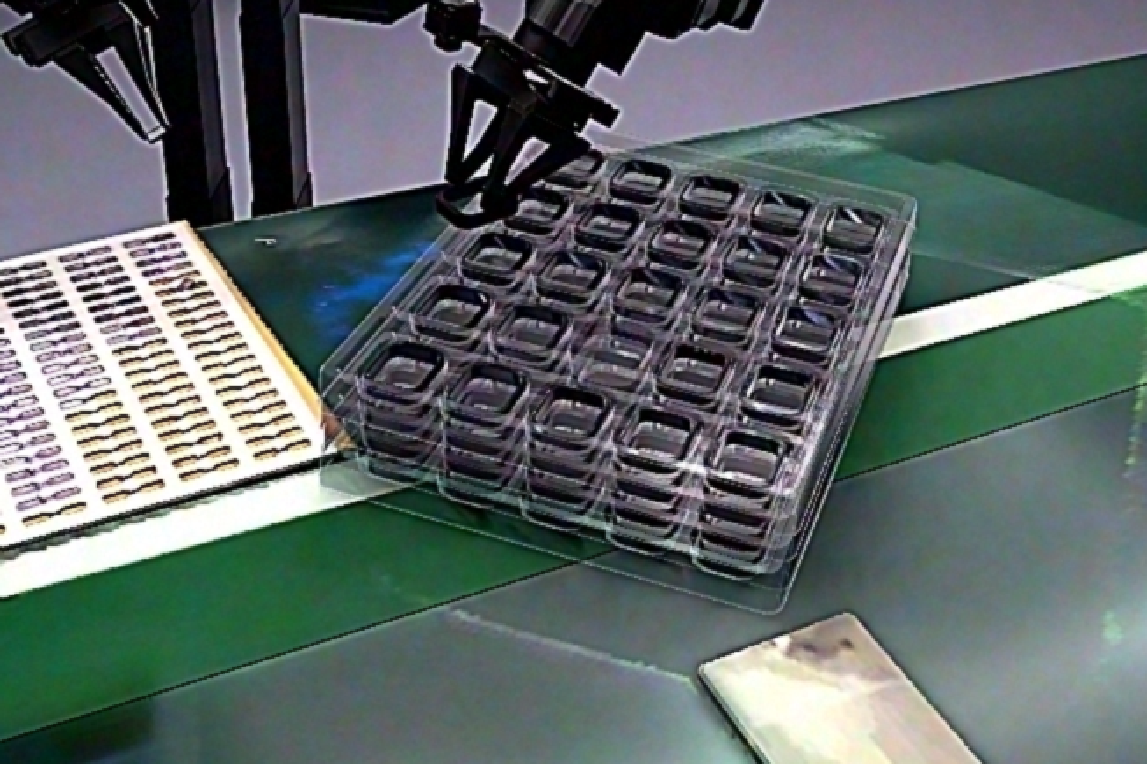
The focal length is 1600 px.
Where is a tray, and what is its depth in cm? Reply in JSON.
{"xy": [680, 580], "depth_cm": 94.5}
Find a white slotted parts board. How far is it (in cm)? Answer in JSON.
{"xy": [236, 383], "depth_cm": 106.7}
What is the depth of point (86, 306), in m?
1.129
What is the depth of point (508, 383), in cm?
99.5
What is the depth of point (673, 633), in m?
0.918
